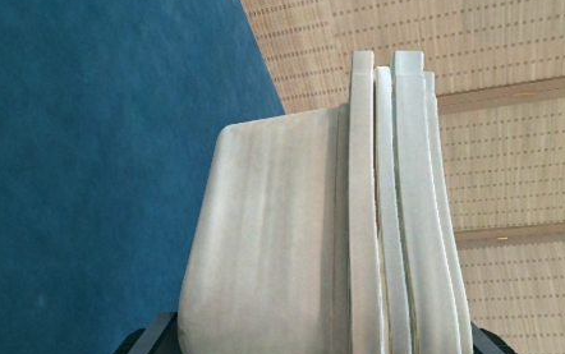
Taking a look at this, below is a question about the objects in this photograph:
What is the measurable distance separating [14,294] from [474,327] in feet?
0.672

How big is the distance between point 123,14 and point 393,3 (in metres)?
0.984

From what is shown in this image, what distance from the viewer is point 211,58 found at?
0.495 metres

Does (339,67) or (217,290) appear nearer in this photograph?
(217,290)

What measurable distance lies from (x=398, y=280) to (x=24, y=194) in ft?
0.668

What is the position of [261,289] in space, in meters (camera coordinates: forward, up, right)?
(0.130, -0.030, -0.006)

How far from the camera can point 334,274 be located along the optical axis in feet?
0.416

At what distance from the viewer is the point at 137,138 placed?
0.347 m

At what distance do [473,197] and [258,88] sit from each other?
1.118m

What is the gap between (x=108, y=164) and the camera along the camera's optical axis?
0.311 metres

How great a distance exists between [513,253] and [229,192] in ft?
5.315

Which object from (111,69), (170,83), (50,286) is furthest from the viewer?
(170,83)

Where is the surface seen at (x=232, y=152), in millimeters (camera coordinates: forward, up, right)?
(161, 8, -17)

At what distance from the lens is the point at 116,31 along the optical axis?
0.338m

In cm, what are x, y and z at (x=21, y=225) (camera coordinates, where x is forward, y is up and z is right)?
(23.9, -2.4, -12.8)

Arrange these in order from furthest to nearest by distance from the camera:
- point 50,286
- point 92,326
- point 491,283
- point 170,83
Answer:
point 491,283 > point 170,83 > point 92,326 > point 50,286

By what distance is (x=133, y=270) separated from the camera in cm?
32.4

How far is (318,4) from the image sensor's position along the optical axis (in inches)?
48.15

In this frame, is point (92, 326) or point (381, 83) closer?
point (381, 83)

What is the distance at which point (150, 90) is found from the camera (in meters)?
0.372

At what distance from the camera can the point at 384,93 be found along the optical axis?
14.7cm

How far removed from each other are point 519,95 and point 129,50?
3.944 feet
